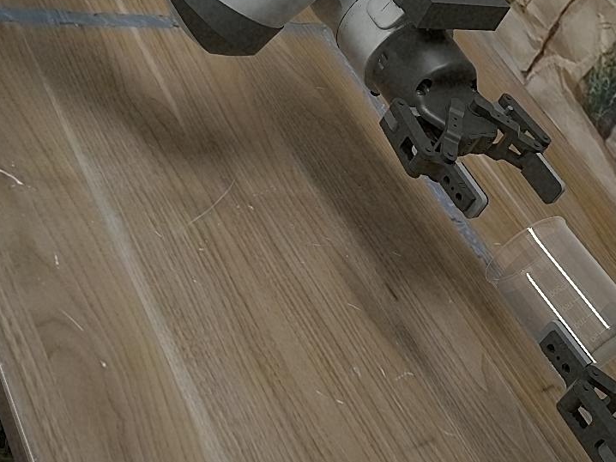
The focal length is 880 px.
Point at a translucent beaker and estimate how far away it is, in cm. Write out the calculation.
Pixel: (535, 289)
Edges: (514, 236), (612, 358)
Size in the image = sqrt((612 - 514)^2 + (358 - 236)^2) = 156 px
True size ≈ 11.0 cm
Distance = focal length * true size / size in the image = 880 * 11.0 / 156 = 62.1 cm
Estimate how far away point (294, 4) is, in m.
0.689
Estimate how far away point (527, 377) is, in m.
0.805
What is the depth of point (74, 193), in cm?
69.9
